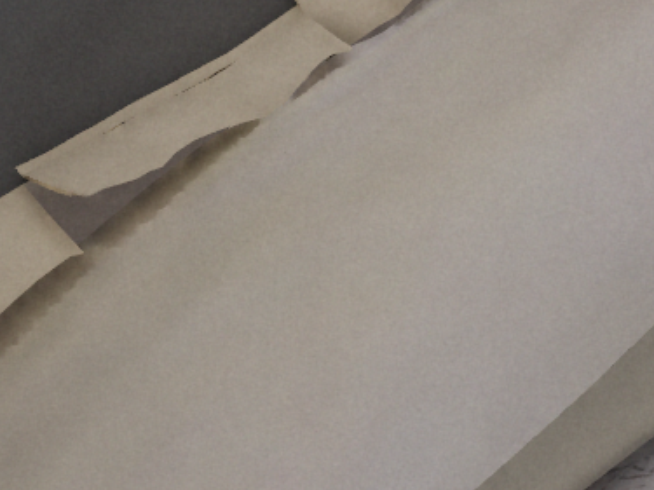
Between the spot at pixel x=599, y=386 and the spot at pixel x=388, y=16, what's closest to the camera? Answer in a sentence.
Checking the spot at pixel x=599, y=386 against the spot at pixel x=388, y=16, the one with less depth is the spot at pixel x=599, y=386.

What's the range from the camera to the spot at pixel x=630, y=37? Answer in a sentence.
The spot at pixel x=630, y=37 lies at roughly 1.093 m from the camera.

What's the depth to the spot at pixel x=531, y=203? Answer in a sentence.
The spot at pixel x=531, y=203 appears at a camera distance of 1.066 m.

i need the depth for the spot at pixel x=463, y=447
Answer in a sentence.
Seen from the camera, the spot at pixel x=463, y=447 lies at a depth of 1.033 m.

